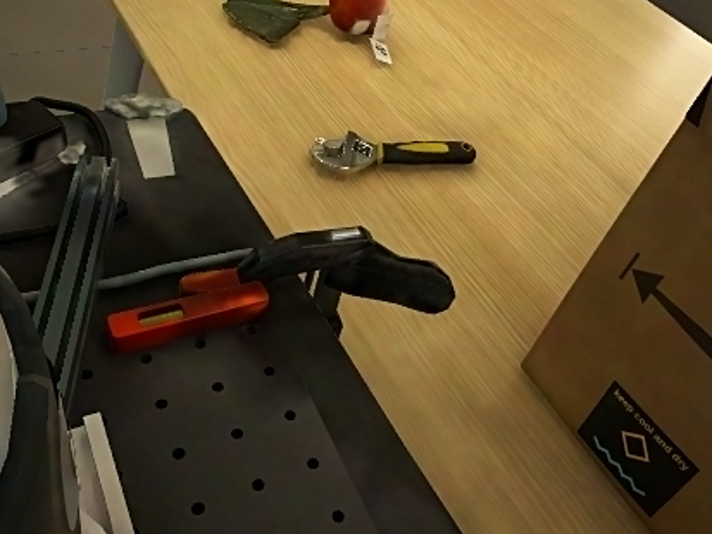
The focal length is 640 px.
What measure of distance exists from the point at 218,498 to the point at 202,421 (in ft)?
0.118

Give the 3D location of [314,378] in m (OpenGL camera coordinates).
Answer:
(-0.021, -0.057, -0.331)

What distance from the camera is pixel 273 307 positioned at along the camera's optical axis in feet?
1.169

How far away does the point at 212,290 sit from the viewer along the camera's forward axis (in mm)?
328

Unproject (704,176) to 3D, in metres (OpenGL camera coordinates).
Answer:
(0.176, 0.046, -0.317)

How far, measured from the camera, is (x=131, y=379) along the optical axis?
11.59 inches

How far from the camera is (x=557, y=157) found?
2.268 ft

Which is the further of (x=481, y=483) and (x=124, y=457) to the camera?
(x=481, y=483)

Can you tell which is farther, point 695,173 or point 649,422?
point 649,422

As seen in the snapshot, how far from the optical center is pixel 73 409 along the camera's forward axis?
276mm

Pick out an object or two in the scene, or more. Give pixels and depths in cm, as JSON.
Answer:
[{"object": "adjustable wrench", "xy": [454, 152], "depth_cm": 62.6}]

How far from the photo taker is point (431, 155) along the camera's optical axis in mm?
616

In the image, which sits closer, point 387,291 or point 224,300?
point 224,300

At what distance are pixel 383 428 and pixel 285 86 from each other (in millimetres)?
448

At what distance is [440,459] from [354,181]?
272mm

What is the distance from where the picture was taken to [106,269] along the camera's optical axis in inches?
13.79

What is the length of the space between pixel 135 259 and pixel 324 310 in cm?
10.9

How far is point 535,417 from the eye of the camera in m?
0.448
